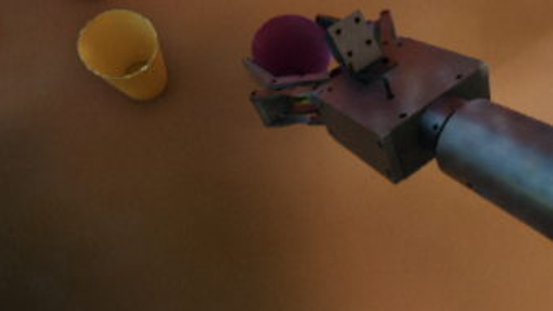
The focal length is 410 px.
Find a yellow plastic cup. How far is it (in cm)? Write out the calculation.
Pixel: (127, 50)
Edges: (108, 81), (148, 20)
Size in pixels = √((148 - 108)² + (81 - 20)²) = 73 px
Real size ≈ 7.8 cm
Distance from the camera = focal length × real size / size in pixels = 410 × 7.8 / 73 = 43.8 cm
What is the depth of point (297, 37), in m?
0.434
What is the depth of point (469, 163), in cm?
20.4
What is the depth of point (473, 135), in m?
0.203
